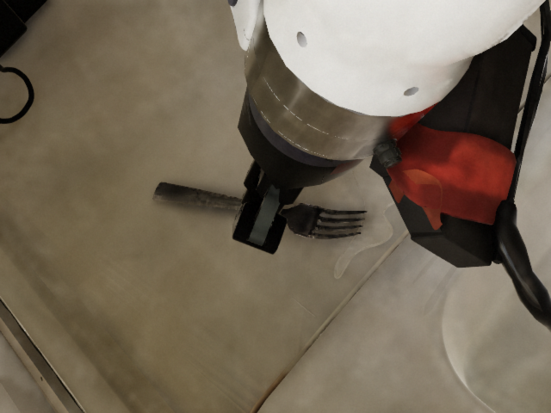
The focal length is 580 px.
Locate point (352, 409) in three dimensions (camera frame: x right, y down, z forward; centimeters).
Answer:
(5.0, 13.0, 37.3)

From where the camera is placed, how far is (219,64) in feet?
1.82

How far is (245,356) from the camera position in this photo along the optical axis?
42.0 cm

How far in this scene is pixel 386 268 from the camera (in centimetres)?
40.7

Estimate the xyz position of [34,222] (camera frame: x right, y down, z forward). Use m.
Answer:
(-0.220, 0.015, 0.529)

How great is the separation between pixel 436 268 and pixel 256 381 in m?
0.15

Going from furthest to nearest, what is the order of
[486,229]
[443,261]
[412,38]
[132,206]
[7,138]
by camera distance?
1. [7,138]
2. [132,206]
3. [443,261]
4. [486,229]
5. [412,38]

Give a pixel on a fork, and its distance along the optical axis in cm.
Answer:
[296, 221], 45.2 cm

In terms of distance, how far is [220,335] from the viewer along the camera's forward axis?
43.2cm

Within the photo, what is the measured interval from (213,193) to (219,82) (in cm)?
12.4

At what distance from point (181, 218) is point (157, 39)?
214mm

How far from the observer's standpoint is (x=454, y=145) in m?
0.27

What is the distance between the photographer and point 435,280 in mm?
392

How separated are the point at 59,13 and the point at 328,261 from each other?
0.44 metres

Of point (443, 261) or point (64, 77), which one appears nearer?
point (443, 261)

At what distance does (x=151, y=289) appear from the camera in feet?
1.53

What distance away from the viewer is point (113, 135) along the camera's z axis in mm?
551

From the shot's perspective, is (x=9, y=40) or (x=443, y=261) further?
(x=9, y=40)
